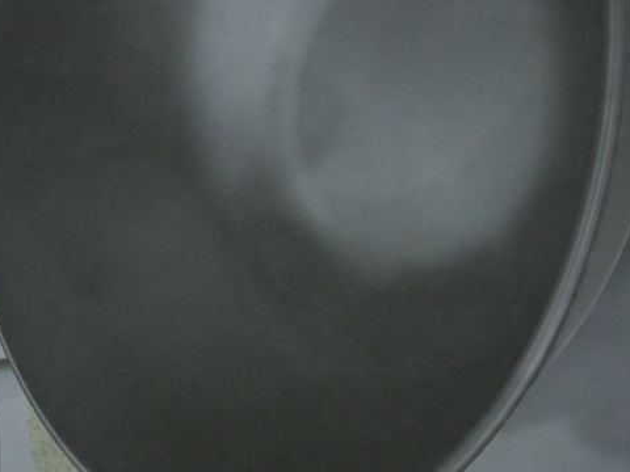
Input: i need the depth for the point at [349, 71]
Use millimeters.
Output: 284
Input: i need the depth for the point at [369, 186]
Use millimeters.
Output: 281
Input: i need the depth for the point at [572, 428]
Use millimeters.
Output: 240
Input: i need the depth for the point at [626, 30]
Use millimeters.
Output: 131
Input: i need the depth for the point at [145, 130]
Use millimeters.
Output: 309
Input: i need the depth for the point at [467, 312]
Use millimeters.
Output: 251
